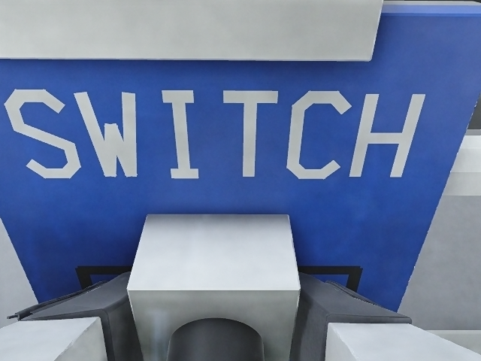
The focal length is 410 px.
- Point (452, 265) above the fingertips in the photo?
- Yes.
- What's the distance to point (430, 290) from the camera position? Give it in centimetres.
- 14.9cm.
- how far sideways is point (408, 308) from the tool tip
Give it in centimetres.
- 6.5cm right.
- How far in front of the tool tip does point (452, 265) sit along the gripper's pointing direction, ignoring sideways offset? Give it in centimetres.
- 6.0cm.
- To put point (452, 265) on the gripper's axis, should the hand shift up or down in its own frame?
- Down.
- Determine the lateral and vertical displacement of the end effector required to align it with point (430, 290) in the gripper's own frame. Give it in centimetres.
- 7.4cm right and 3.4cm down.
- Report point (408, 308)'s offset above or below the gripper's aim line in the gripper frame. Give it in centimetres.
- 3.8cm down.
